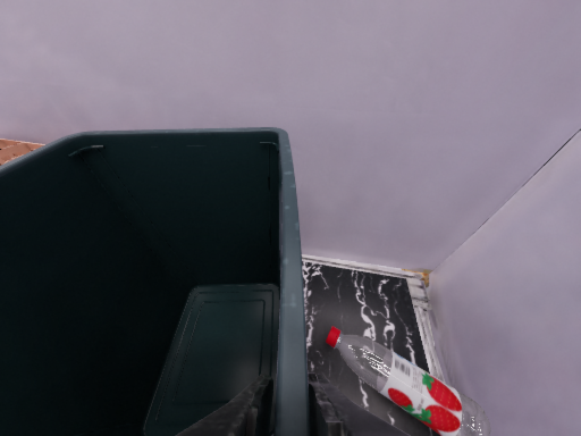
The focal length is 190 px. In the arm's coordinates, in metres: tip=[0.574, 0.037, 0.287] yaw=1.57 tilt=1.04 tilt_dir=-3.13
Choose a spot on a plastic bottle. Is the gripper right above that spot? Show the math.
Plastic bottle: pixel (451, 419)
Spot straight below the gripper: (292, 400)
Error right in the picture ≈ 0.216 m
Error up in the picture ≈ -0.021 m
Picture right, in the arm's axes = (cos(yaw), sin(yaw)) = (cos(1.57), sin(1.57)) = (0.001, 1.000)
Picture up, in the arm's axes = (-sin(yaw), cos(yaw)) = (-1.000, 0.001)
Move = error right × picture right + error up × picture up = 0.216 × (0.001, 1.000) + (-0.021) × (-1.000, 0.001) = (0.021, 0.216) m
Target = tip + move = (0.574, 0.037) + (0.021, 0.216) = (0.595, 0.253) m
Length of the move = √(0.021² + 0.216²) = 0.217 m
Lined up (within 0.02 m)? 0.217 ≥ 0.02, so no
